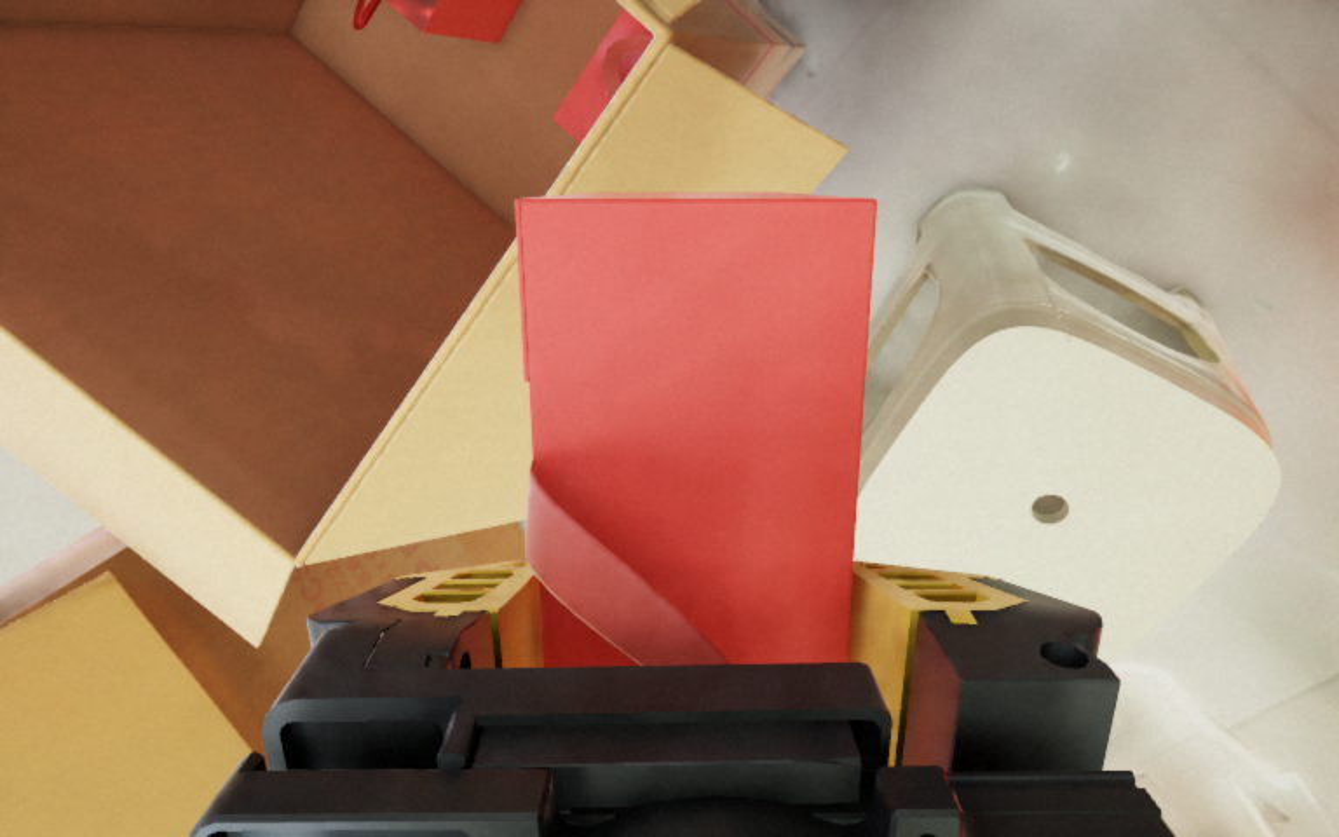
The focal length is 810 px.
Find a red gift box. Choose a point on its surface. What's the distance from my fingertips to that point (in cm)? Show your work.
Where the fingertips would meet: at (692, 591), depth ≈ 18.0 cm
Red gift box: at (680, 494), depth ≈ 14.2 cm
Ahead = object depth − fingertip depth = 14.2 − 18.0 = -3.8 cm
Right of the fingertips ≈ -0.3 cm
Down from the fingertips ≈ -2.5 cm
Straight-line distance = √(ahead² + right² + down²) = √((-3.8)² + (-0.3)² + (-2.5)²) = 4.6 cm
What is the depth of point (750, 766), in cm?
8.3
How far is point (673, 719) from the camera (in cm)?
8.8
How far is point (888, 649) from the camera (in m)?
0.128
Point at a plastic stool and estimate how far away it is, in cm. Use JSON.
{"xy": [1132, 548], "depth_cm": 55.6}
